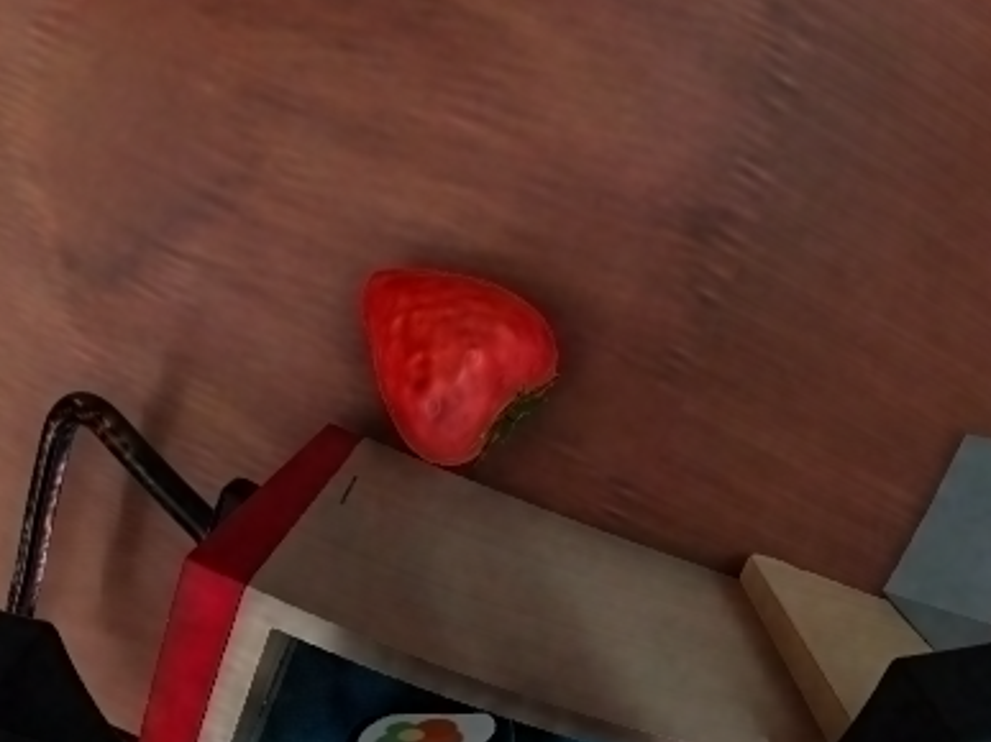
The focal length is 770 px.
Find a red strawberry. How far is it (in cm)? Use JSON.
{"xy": [446, 369], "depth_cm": 15.2}
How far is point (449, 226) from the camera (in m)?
0.190
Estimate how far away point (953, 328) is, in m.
0.183
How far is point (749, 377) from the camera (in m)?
0.188
